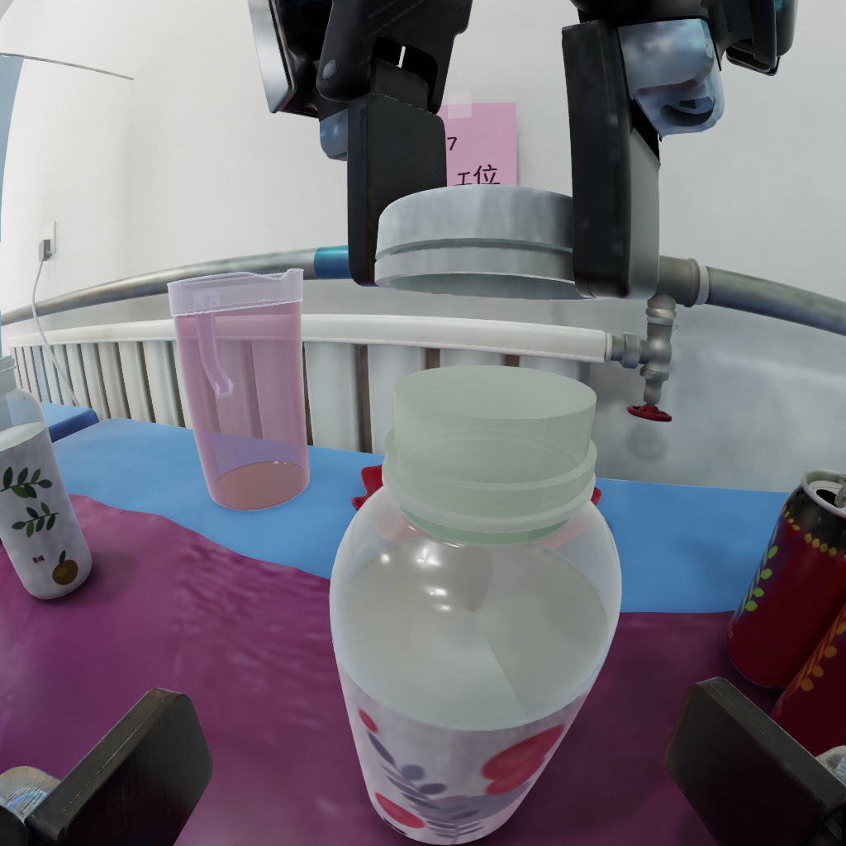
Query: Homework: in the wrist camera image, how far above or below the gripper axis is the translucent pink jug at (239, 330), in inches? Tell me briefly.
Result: 4.8 in up in the tool frame.
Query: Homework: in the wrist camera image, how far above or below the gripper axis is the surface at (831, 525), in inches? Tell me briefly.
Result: 0.4 in up in the tool frame.
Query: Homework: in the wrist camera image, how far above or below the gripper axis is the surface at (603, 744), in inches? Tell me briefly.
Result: 3.8 in down in the tool frame.
